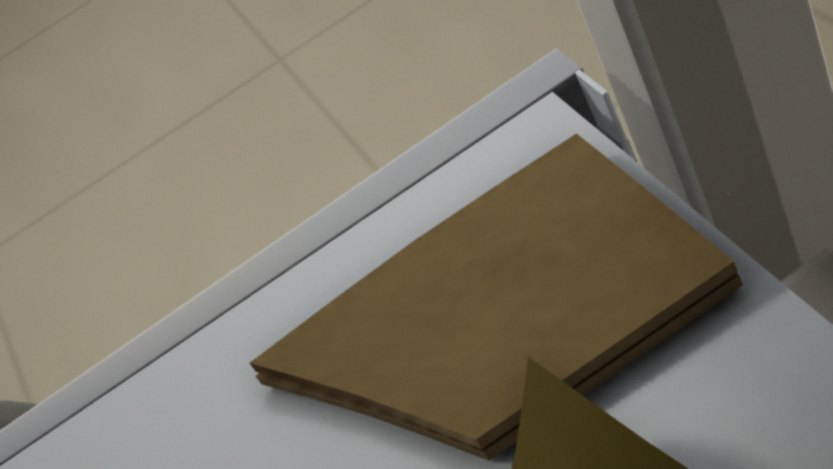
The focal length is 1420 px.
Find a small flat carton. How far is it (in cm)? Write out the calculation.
Location: (543, 265)
Endpoints: (361, 413), (663, 203)
Size in the image = √((663 - 361)² + (413 - 203)²) = 368 px
Real size ≈ 8.7 cm
Depth = focal length · real size / size in the image = 1420 · 8.7 / 368 = 33.6 cm
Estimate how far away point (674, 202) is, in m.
0.346
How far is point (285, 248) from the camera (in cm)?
39.5
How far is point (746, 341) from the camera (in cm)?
30.8
